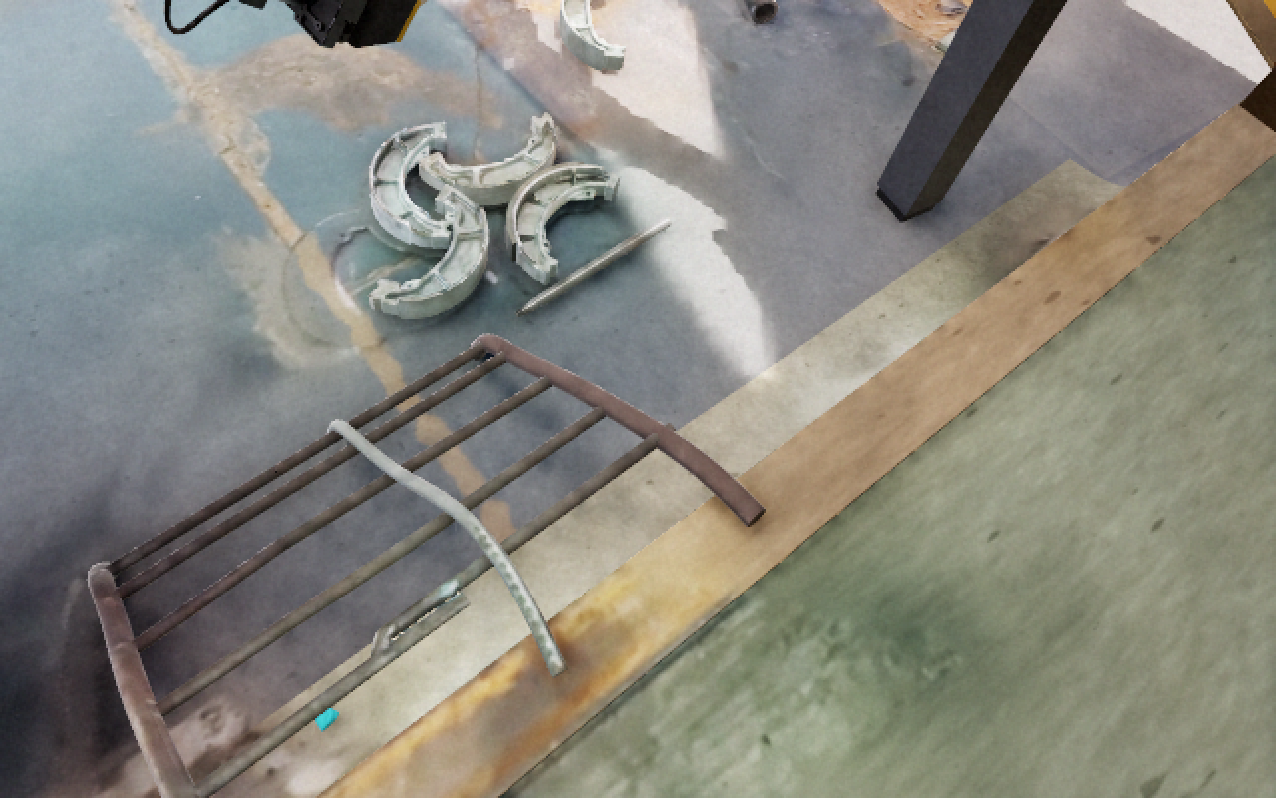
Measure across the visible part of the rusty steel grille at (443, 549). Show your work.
Actual size ≈ 29.3 cm
Opposite edges: (133, 730), (661, 423)
Apparent size = √((661 - 133)² + (730 - 423)²) = 611 px
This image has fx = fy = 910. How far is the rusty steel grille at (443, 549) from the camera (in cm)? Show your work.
Depth = focal length · actual size / apparent size = 910 · 29.3 / 611 = 43.6 cm
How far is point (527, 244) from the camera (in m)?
0.725
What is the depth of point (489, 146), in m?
0.790
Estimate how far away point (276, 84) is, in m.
0.791
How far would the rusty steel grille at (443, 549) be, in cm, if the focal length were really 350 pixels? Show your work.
Depth = focal length · actual size / apparent size = 350 · 29.3 / 611 = 16.8 cm
